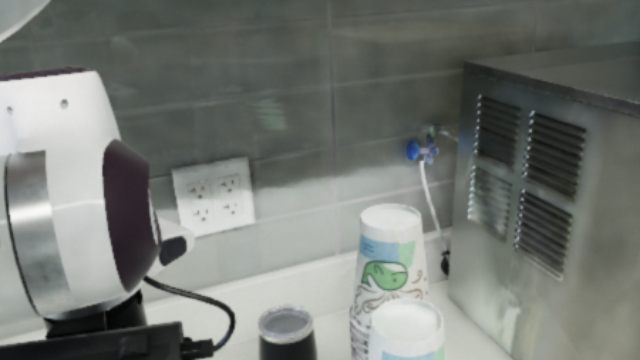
Q: which of pixel x=57, y=221 and pixel x=104, y=64 does the camera see from farther away
A: Pixel x=104, y=64.
Q: which of pixel x=114, y=108 and pixel x=470, y=306 does the camera see from farther away
A: Pixel x=470, y=306.
Q: which of pixel x=90, y=238 and pixel x=160, y=357 does the camera see from farther away
A: Pixel x=160, y=357.
